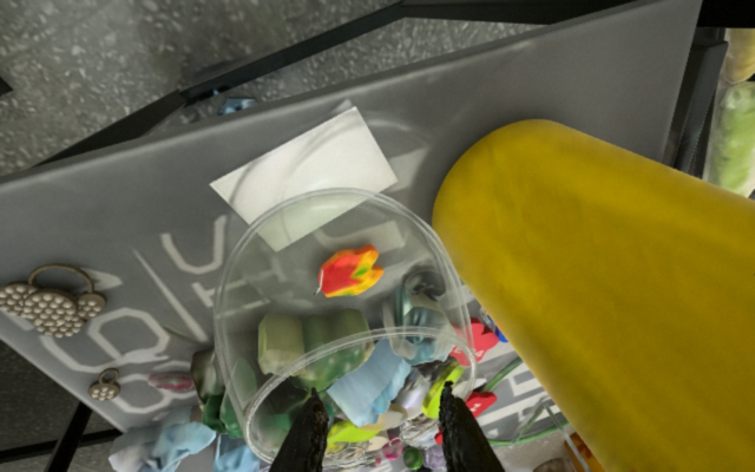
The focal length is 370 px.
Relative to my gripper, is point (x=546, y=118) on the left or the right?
right

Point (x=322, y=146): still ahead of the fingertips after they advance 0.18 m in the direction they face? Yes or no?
No.

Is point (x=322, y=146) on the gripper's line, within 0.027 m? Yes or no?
No.

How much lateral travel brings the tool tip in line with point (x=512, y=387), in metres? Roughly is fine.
right by 0.10

